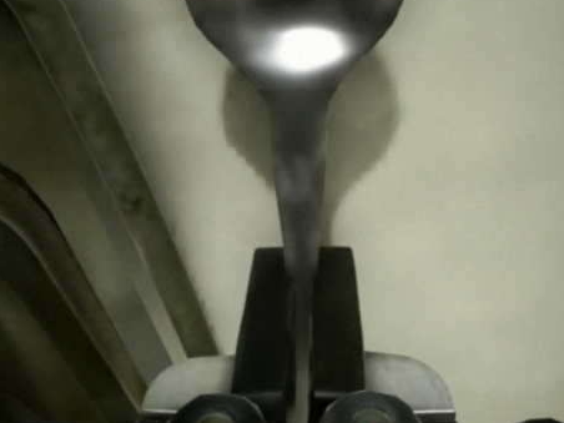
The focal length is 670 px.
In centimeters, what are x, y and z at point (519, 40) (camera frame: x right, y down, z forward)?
(4.3, -3.1, 12.0)

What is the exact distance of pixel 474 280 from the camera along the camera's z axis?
0.486 feet

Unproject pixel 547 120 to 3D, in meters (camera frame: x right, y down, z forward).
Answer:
(0.052, -0.018, 0.129)

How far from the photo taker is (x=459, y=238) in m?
0.141

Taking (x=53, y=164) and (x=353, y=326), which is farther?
(x=53, y=164)

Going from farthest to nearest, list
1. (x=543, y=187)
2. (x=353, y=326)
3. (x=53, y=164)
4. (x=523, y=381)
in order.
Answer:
(x=523, y=381) → (x=543, y=187) → (x=53, y=164) → (x=353, y=326)

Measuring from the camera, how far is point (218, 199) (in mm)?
127

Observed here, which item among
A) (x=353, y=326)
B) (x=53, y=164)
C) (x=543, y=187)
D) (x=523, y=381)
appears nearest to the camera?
(x=353, y=326)

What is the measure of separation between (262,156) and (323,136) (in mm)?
26

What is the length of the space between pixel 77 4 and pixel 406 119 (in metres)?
0.059

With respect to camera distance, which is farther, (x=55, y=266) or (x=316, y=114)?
(x=55, y=266)

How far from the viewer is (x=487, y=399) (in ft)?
0.561

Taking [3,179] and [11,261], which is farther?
[11,261]

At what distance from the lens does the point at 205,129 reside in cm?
11.9

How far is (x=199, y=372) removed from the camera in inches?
3.62

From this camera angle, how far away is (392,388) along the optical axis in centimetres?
8.8

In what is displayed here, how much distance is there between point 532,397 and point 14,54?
14.8cm

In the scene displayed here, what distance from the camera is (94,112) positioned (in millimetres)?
104

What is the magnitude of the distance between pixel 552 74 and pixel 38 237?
0.101m

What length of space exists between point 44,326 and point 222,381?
0.272ft

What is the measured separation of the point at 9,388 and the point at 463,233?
0.117m

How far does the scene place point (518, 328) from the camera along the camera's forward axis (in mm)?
159

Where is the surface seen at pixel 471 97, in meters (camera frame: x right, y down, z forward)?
(0.035, -0.021, 0.124)
